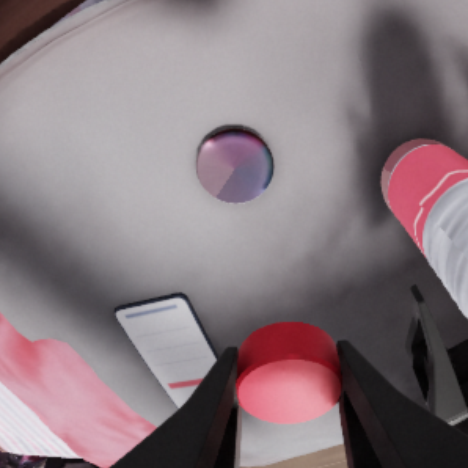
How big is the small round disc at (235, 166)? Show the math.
True size ≈ 5.4 cm
Edge pixels: (196, 166), (274, 166)
Apparent size = 274 − 196 = 78 px
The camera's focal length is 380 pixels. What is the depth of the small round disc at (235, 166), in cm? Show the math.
Depth = focal length × true size ÷ apparent size = 380 × 5.4 ÷ 78 = 26.3 cm
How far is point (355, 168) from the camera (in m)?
0.273
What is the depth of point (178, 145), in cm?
26.4
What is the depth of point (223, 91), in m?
0.249
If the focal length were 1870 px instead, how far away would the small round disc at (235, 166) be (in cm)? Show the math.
Depth = focal length × true size ÷ apparent size = 1870 × 5.4 ÷ 78 = 129.5 cm
